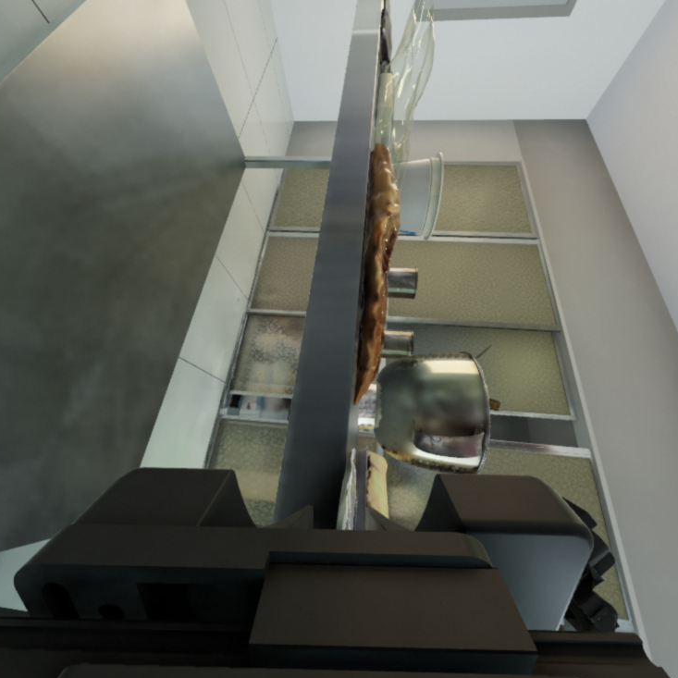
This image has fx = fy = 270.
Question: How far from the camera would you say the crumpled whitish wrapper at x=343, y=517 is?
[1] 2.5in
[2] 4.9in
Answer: [2] 4.9in

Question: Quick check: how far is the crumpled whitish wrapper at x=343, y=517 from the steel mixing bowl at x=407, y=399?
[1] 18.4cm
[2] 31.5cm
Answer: [2] 31.5cm

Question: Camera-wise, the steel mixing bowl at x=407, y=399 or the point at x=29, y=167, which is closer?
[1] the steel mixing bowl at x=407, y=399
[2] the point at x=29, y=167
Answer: [1] the steel mixing bowl at x=407, y=399

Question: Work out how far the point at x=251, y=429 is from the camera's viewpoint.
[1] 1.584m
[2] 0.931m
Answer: [1] 1.584m

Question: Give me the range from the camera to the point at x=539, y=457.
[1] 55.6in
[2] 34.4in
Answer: [1] 55.6in

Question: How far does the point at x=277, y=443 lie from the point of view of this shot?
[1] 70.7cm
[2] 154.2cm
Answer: [2] 154.2cm

